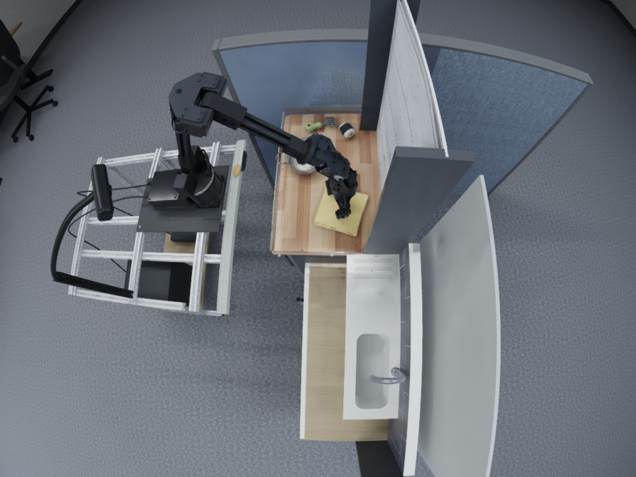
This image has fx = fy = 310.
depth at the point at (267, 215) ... 1.4 m
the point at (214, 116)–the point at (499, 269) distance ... 1.3 m
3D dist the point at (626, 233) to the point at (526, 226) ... 0.9 m
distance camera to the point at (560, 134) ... 1.4 m
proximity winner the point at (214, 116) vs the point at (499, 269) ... the point at (214, 116)
